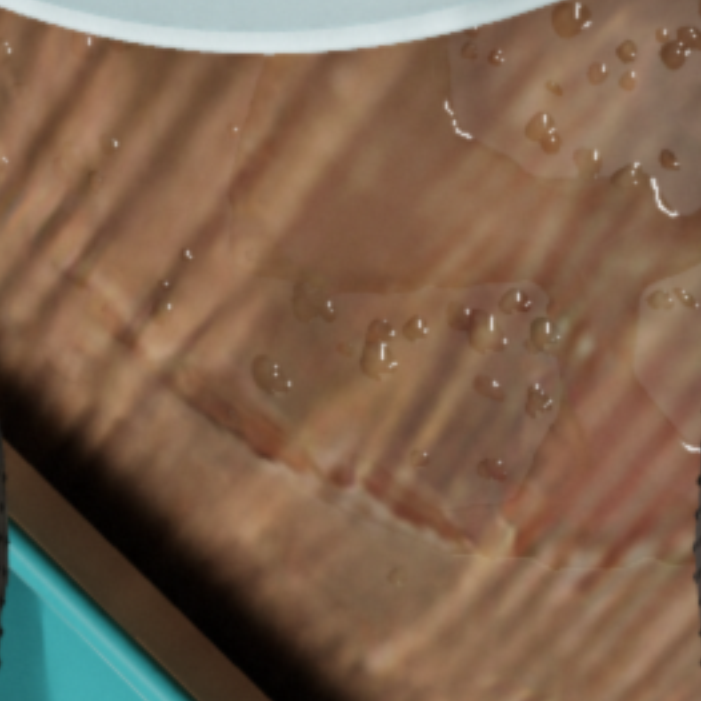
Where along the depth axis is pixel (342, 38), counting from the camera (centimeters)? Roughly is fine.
13 cm
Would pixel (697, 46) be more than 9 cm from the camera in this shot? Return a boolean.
true
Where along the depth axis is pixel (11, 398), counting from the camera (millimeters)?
220 mm
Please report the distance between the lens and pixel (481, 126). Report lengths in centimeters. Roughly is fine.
17 cm
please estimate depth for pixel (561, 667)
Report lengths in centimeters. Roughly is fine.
20 cm
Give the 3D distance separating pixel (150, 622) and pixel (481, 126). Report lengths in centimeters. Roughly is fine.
8 cm
